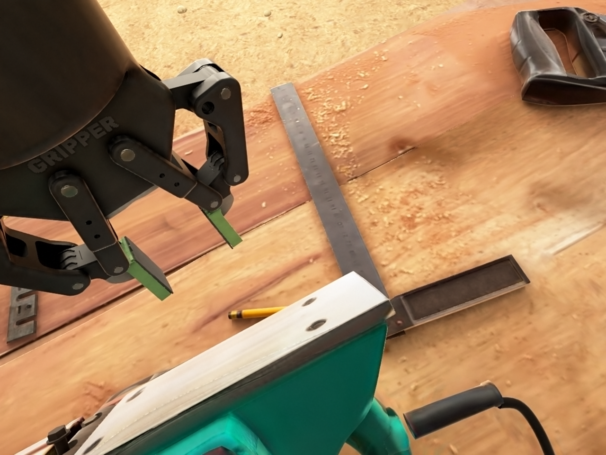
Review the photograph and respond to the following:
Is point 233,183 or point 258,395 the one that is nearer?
point 258,395

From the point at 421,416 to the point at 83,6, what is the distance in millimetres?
237

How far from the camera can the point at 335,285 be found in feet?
0.727

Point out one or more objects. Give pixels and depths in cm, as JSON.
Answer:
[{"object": "grey slotted blade", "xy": [22, 309], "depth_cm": 32.8}, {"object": "black screw", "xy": [61, 434], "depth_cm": 18.5}, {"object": "yellow pencil", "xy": [237, 315], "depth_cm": 29.5}, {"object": "hand saw", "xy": [542, 65], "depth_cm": 34.5}, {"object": "try square", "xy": [456, 297], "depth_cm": 27.5}]

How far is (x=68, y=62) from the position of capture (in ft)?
0.317

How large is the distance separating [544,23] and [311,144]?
0.303 metres

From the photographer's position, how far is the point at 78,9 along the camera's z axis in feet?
0.323

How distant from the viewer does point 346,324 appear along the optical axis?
6.20 inches

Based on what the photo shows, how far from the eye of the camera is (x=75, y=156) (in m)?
0.133

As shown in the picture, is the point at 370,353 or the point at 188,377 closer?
the point at 370,353

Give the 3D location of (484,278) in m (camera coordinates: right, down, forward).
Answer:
(0.147, 0.041, 0.279)

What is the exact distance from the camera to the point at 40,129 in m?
0.098

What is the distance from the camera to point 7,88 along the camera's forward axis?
8.8 cm

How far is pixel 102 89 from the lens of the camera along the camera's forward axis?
0.107 metres

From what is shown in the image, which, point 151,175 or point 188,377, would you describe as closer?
point 151,175

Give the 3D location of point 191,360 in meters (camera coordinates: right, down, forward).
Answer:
(-0.073, 0.087, 0.226)

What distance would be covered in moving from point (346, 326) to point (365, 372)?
0.022m
